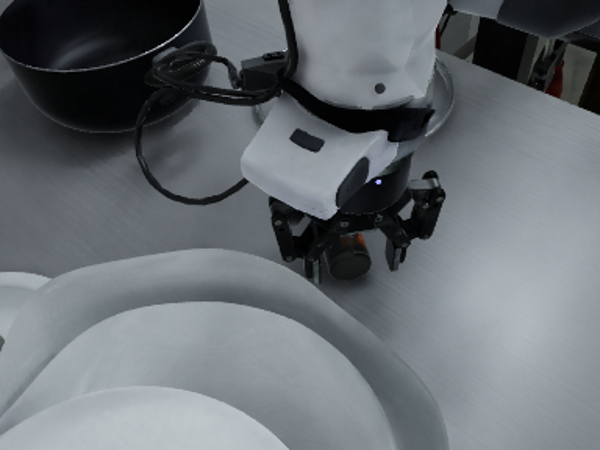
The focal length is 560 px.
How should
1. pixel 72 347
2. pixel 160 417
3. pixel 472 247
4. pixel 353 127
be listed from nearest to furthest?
pixel 160 417 → pixel 72 347 → pixel 353 127 → pixel 472 247

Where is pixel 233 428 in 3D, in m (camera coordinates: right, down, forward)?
(-0.020, 0.062, 0.169)

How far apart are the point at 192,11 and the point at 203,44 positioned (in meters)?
0.190

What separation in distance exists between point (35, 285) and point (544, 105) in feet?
1.938

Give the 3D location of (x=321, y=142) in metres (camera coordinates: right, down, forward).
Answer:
(0.012, -0.047, 0.316)

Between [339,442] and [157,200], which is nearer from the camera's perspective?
[339,442]

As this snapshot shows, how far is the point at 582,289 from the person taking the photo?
1.644 ft

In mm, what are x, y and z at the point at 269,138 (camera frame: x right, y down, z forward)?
(-18, -51, 329)

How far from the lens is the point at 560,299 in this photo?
497mm

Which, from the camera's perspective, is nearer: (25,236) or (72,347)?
(72,347)

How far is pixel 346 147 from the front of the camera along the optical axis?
1.029 feet

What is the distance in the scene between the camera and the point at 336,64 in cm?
29.4

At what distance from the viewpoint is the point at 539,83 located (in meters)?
0.723

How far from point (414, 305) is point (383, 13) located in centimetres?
30.5

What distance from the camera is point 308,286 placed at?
0.208 metres

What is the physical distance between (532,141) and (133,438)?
1.884 feet

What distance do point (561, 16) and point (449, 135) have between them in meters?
0.343

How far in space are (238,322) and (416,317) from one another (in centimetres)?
30.1

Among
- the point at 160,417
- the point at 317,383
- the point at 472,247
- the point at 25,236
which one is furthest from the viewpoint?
the point at 25,236

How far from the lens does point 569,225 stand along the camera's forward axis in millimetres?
547

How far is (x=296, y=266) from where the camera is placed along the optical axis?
54.3 cm

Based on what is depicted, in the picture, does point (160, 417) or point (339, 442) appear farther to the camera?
point (339, 442)

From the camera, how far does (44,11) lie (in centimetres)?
73.9
